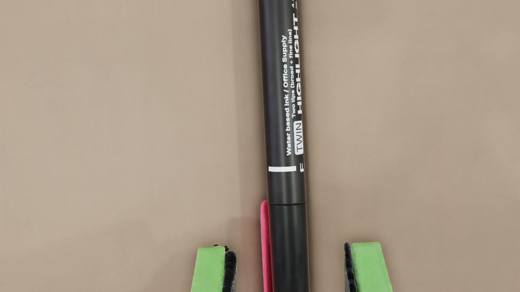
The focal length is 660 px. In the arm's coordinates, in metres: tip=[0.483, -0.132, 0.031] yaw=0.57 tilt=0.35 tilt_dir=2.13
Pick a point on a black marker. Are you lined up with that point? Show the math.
Black marker: at (272, 39)
Going straight down, the gripper lands at: (289, 266)
Gap right in the picture ≈ -0.002 m
Gap up in the picture ≈ 0.060 m
Picture right, in the arm's axes = (cos(yaw), sin(yaw)) = (cos(0.57), sin(0.57)) = (0.842, 0.540)
Picture up, in the arm's axes = (-sin(yaw), cos(yaw)) = (-0.540, 0.842)
Move = gap right × picture right + gap up × picture up = -0.002 × (0.842, 0.540) + 0.060 × (-0.540, 0.842) = (-0.034, 0.049) m
New position = tip + move = (0.483, -0.132) + (-0.034, 0.049) = (0.449, -0.083) m
Distance to move = √((-0.034)² + 0.049²) = 0.060 m
Lined up (within 0.02 m)? 0.060 ≥ 0.02, so no
